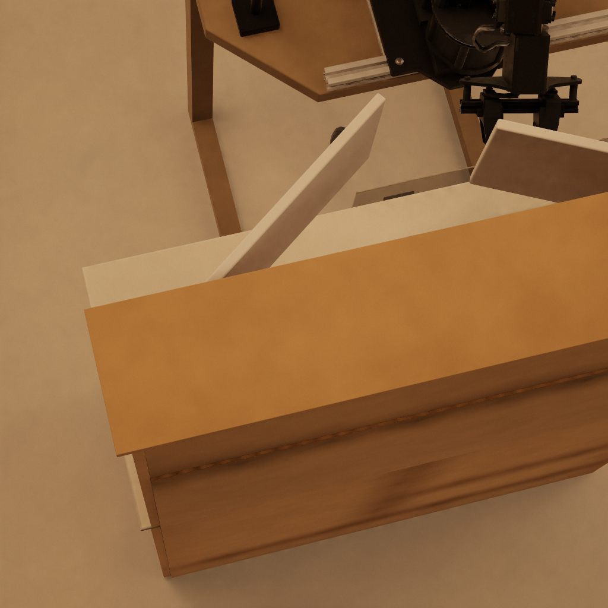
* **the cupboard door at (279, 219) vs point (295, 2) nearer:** cupboard door at (279, 219)
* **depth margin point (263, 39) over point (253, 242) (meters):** 0.5
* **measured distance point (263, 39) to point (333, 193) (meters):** 0.4
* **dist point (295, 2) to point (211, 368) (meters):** 0.6
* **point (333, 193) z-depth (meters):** 1.3
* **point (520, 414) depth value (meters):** 1.4
